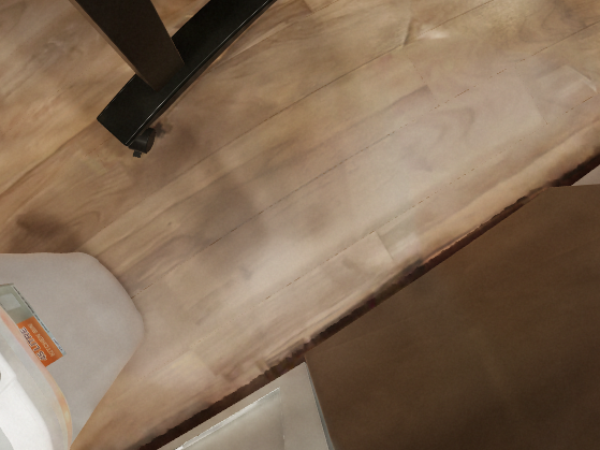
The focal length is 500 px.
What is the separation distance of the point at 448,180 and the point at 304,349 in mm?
458

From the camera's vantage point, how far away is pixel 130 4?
1.826 ft

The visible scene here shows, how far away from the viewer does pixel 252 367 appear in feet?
3.24

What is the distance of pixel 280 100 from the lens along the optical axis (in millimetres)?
986

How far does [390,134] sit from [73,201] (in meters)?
0.66

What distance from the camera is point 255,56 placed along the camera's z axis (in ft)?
3.22

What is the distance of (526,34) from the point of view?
1020mm

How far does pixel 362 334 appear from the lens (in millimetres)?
814

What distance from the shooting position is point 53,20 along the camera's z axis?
0.95 m

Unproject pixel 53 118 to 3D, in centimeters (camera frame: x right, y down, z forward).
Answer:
(-51.5, -23.7, 95.6)

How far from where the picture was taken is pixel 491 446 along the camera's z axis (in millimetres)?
356

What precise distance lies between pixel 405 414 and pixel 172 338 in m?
0.61

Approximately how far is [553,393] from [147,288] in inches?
31.51

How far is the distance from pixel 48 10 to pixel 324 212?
2.486ft

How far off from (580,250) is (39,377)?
0.67 meters

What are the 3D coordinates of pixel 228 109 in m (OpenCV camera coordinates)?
(-0.142, -0.233, 0.980)

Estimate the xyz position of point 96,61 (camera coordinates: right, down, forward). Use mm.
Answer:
(-423, -353, 961)

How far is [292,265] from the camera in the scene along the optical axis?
3.252 feet
